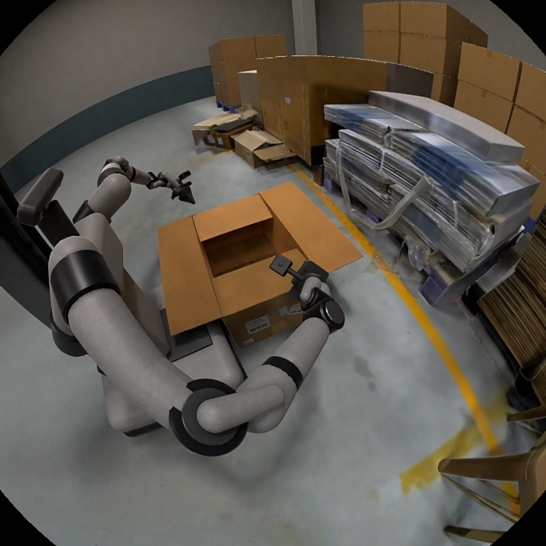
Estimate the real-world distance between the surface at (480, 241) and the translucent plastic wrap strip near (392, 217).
about 39.2 cm

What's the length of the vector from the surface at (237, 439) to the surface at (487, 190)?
about 81.1 cm

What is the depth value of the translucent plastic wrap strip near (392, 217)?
about 88.0 cm

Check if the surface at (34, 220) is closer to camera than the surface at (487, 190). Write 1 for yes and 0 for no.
1

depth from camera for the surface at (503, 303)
about 60.5 cm

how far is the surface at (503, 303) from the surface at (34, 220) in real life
about 129.5 cm

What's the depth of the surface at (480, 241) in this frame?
about 54.5 cm

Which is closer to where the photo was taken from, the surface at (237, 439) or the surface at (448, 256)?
the surface at (237, 439)

